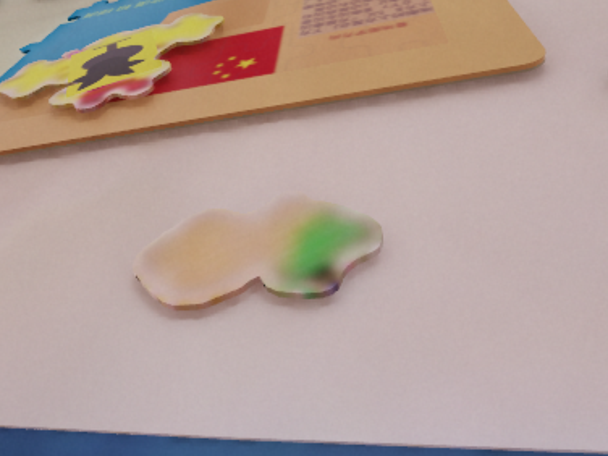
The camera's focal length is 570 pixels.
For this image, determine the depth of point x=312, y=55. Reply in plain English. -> The image puts point x=312, y=55 at a depth of 0.143 meters.
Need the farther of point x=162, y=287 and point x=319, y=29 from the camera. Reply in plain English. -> Depth comparison of point x=162, y=287 and point x=319, y=29: the farther is point x=319, y=29.
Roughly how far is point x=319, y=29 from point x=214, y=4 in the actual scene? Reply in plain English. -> In the real scene, point x=319, y=29 and point x=214, y=4 are separated by 0.062 meters, point to point.
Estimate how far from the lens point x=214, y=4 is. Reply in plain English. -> The z-distance from the camera to point x=214, y=4 is 0.198 meters.
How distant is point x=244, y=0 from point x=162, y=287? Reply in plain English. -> In the real scene, point x=162, y=287 and point x=244, y=0 are separated by 0.137 meters, point to point.
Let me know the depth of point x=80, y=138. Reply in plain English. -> Point x=80, y=138 is at a depth of 0.134 meters.
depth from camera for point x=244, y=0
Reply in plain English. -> The estimated depth of point x=244, y=0 from the camera is 0.193 meters.
